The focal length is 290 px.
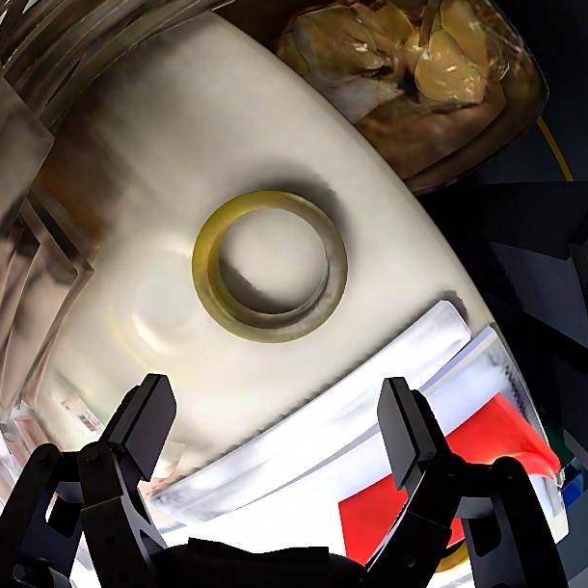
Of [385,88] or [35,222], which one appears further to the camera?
[385,88]

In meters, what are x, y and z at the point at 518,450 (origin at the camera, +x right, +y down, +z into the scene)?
(0.173, 0.121, 0.152)

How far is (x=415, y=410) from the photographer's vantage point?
8.1cm

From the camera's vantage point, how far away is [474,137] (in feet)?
1.205

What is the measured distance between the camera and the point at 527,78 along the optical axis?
0.816 feet

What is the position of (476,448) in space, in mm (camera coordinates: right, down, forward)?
(153, 130, 184)

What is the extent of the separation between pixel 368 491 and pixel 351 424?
10.4 cm

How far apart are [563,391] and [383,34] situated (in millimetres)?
911

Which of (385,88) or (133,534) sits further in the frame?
(385,88)

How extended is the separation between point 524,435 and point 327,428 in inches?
6.41

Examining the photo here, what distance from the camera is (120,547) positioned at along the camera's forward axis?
3.5cm

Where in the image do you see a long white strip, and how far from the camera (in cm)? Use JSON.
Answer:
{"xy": [440, 337], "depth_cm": 18.0}

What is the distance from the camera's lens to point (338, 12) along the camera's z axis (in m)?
0.353

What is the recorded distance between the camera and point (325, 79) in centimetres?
40.4

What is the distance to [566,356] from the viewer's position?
27.71 inches

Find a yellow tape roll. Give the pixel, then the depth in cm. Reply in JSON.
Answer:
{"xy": [221, 299], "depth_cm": 17.2}

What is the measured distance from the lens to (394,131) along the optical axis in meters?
0.440

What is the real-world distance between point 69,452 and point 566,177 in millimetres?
1623

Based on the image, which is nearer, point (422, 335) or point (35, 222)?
point (35, 222)
